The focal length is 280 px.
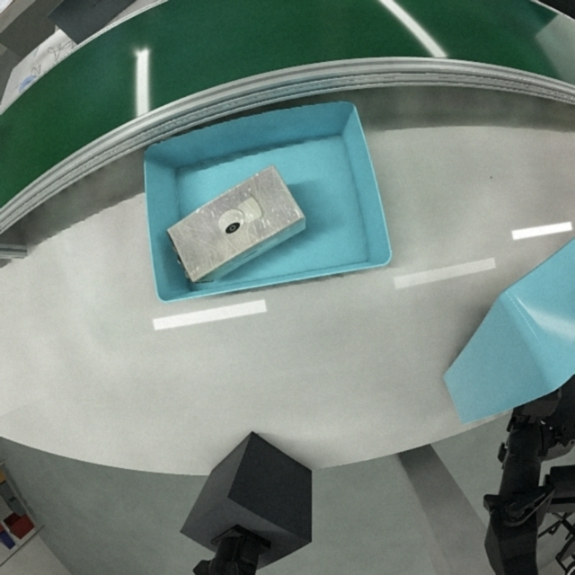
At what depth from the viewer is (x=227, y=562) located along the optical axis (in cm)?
20.8

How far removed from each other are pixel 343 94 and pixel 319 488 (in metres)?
1.66

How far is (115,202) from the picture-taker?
0.46 metres

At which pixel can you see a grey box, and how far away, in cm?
(221,227), 34.5 cm

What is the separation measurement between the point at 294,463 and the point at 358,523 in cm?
143.5

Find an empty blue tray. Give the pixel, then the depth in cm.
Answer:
[485, 378], 25.2 cm

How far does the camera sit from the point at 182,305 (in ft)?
1.48

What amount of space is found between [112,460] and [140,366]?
0.30 metres

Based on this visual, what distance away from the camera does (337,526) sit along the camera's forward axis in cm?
125.0

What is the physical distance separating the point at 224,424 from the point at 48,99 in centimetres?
66.7

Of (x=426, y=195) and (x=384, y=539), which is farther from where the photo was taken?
(x=384, y=539)

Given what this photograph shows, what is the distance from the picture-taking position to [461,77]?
24.7 cm

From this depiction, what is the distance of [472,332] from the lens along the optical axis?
417 mm

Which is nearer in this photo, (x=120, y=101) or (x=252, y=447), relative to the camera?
(x=120, y=101)

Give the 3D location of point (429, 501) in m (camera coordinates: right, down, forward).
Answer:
(0.299, 0.450, 0.414)

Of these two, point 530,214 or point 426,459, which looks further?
point 426,459

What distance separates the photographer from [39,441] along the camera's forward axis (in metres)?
0.51

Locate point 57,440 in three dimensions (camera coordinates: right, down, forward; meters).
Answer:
(-0.632, 0.420, 0.501)

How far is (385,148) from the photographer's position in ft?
1.36
